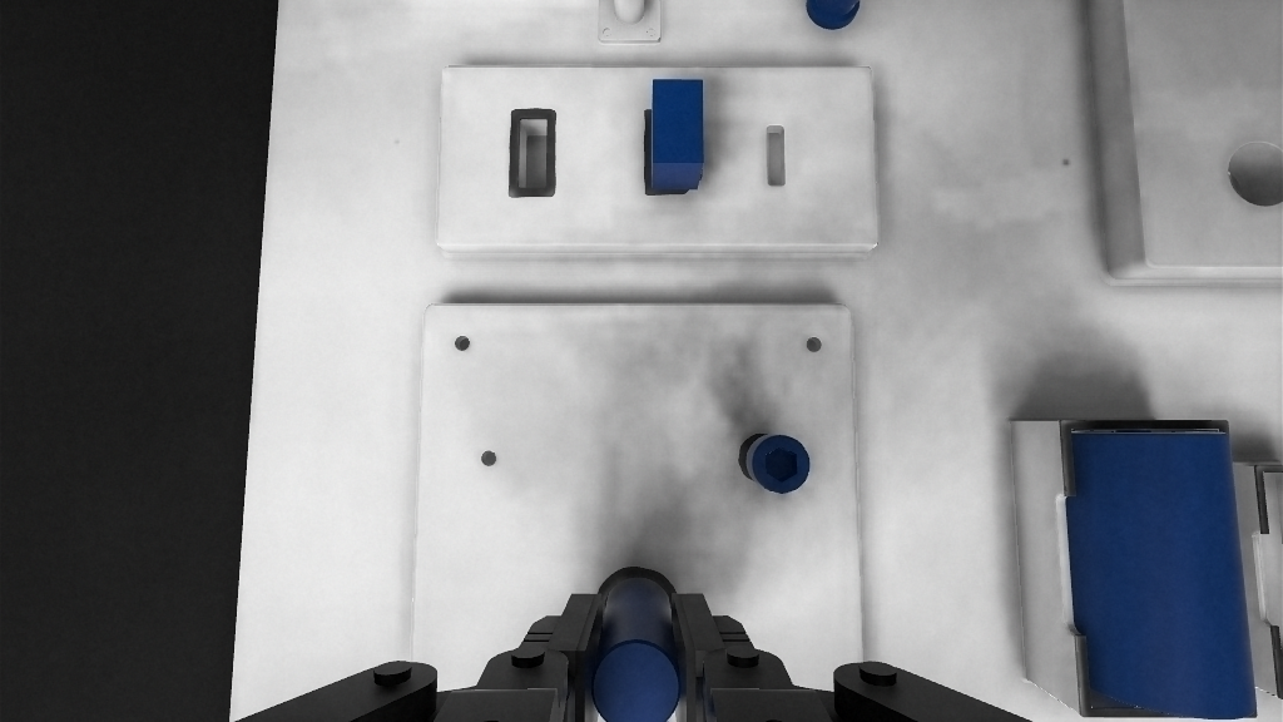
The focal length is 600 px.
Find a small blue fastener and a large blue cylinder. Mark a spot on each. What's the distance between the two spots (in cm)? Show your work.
Small blue fastener: at (773, 470), depth ≈ 13.6 cm
Large blue cylinder: at (1177, 656), depth ≈ 12.4 cm
Offset in the image plane ≈ 8.8 cm
Depth offset = 13.6 − 12.4 = 1.2 cm
Distance = √(offset in the image plane² + depth offset²) = √(8.8² + 1.2²) = 8.9 cm
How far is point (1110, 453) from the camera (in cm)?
13.3
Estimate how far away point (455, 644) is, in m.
0.147
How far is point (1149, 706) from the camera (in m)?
0.125
